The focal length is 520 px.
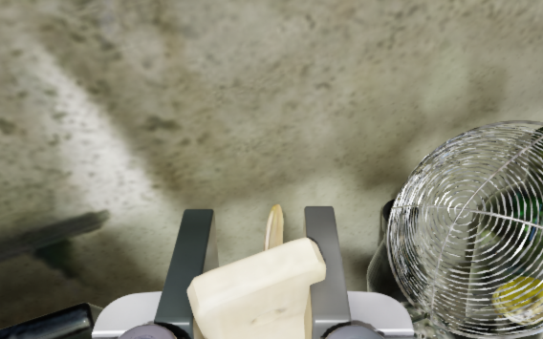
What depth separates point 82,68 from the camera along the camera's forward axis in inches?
11.40

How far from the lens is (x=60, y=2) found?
0.863ft

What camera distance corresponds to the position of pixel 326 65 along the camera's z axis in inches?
13.10

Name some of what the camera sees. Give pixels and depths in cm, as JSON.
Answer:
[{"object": "wooden spoon", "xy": [274, 224], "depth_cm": 38.6}, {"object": "round wire mesh utensil", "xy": [429, 158], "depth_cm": 36.2}]

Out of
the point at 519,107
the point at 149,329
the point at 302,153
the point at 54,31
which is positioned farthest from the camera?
the point at 519,107

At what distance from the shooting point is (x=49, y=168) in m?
0.328

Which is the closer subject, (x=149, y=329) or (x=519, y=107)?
(x=149, y=329)

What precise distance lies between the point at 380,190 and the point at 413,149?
0.046 metres

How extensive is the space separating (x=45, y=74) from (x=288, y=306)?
232mm

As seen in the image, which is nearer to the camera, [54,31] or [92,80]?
[54,31]

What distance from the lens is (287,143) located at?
0.369m

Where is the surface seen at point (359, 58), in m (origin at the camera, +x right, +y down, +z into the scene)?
(0.057, -0.071, 0.336)

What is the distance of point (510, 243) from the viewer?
1.392ft

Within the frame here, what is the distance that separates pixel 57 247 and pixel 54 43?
0.162 meters

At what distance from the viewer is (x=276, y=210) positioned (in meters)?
0.383

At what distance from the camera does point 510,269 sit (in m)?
0.444

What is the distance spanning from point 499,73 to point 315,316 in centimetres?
33.9

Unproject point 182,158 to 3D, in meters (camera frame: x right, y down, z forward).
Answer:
(-0.060, -0.008, 0.352)
